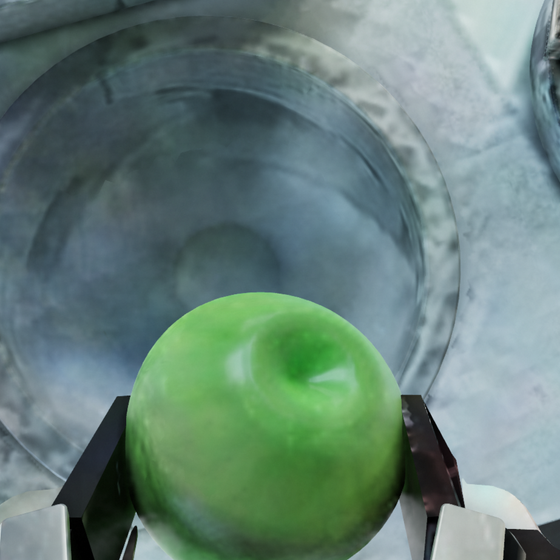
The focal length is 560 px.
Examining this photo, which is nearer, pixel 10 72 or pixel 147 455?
pixel 147 455

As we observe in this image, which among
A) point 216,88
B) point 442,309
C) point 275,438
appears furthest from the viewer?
point 216,88

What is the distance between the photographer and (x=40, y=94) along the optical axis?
0.609 ft

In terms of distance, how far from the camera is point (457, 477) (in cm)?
10.7

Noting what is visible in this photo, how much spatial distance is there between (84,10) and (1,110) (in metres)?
0.04

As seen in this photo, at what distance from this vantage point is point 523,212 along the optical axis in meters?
0.19

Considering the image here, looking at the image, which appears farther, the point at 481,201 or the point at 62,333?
the point at 62,333

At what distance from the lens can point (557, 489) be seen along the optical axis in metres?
0.18

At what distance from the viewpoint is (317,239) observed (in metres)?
0.24

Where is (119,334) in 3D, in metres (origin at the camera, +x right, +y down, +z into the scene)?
(-0.066, 0.022, 0.232)

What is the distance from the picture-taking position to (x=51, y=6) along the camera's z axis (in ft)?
0.58

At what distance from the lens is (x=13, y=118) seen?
0.608 ft

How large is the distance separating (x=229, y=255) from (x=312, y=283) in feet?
0.13

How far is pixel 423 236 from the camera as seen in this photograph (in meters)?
0.18

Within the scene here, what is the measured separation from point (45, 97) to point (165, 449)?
134mm

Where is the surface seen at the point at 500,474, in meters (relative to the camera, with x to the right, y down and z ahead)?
(0.072, 0.064, 0.182)

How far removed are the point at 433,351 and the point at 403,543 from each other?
6.3 centimetres
